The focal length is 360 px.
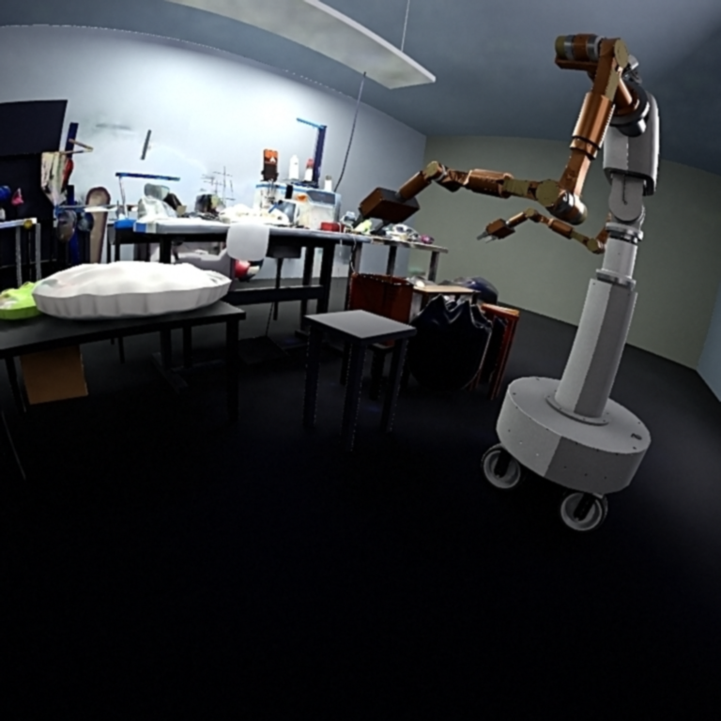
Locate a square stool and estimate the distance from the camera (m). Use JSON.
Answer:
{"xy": [378, 328], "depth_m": 1.196}

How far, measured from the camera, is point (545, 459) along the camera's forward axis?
881 millimetres

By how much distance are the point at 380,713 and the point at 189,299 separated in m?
1.151

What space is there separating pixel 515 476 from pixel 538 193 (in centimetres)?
89.0

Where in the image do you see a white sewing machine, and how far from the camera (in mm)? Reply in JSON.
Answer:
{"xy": [324, 211], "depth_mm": 1816}

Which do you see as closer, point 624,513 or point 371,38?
point 624,513

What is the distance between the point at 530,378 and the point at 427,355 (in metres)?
0.518

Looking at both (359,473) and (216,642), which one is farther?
(359,473)

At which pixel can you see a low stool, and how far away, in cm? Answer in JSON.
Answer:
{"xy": [378, 362], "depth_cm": 159.5}

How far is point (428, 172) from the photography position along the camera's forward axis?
81.2cm

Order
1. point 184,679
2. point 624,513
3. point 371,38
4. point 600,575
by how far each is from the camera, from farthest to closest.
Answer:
point 371,38 > point 624,513 > point 600,575 > point 184,679

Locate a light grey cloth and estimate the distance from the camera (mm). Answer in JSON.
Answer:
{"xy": [253, 243], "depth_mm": 1322}

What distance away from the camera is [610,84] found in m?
0.440

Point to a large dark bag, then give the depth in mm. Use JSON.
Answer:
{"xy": [434, 358], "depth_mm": 1626}

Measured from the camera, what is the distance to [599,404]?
0.928m

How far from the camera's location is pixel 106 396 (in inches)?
50.99

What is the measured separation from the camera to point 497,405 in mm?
1790

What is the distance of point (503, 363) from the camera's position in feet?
5.944

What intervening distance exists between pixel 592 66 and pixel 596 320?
2.295ft

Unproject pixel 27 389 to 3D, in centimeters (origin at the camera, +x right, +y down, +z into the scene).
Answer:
(-144.0, 12.4, 105.4)

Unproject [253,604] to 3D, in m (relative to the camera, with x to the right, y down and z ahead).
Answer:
(-0.235, 0.533, 0.625)

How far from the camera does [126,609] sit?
0.512 m
